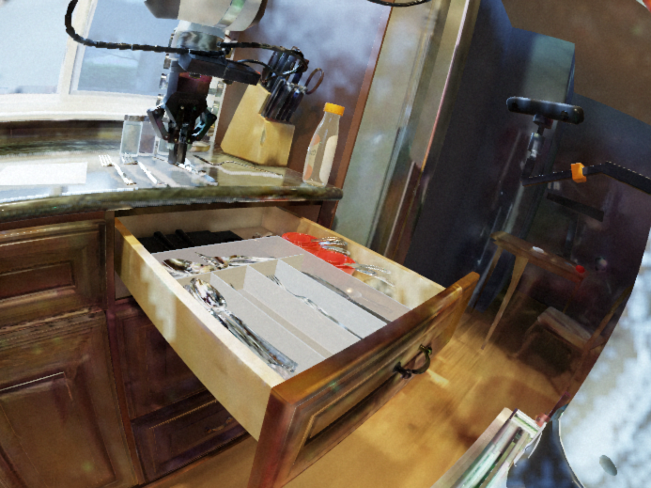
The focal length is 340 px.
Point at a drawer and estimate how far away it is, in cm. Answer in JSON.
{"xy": [41, 287], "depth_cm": 38.5}
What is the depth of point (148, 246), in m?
0.611
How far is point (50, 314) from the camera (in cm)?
40.3
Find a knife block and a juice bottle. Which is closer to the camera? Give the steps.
Knife block: pixel (254, 130), depth: about 79.7 cm
Juice bottle: pixel (323, 151), depth: about 70.4 cm
Comparison: 70.4 < 79.7
Closer: juice bottle
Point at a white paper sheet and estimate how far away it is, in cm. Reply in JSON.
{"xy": [54, 175], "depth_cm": 40.6}
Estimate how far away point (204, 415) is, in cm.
81.5
